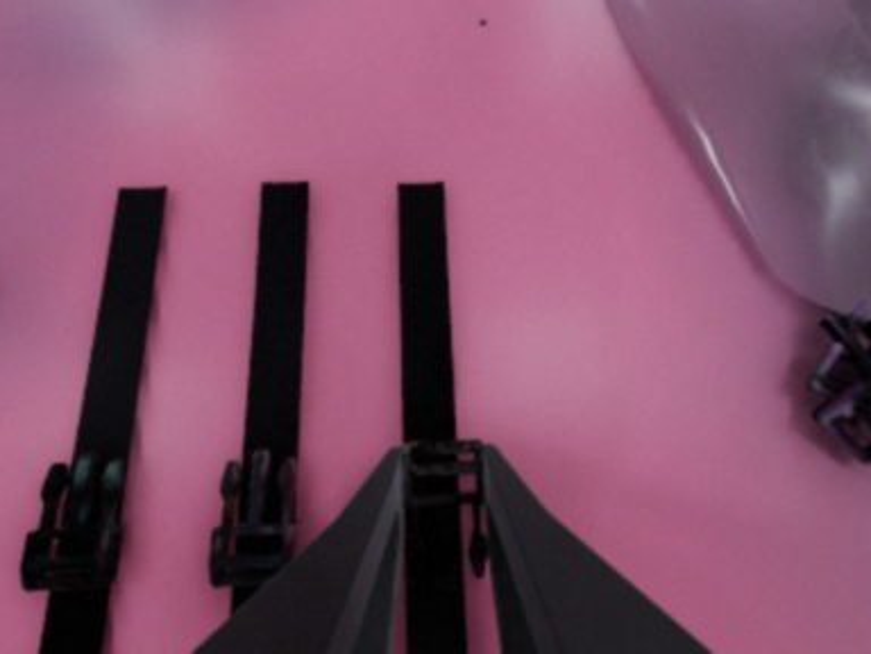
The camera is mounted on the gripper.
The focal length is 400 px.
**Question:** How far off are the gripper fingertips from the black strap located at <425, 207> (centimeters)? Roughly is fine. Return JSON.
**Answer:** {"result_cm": 9}

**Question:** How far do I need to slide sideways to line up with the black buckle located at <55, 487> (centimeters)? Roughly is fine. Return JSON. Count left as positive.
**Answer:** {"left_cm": 11}

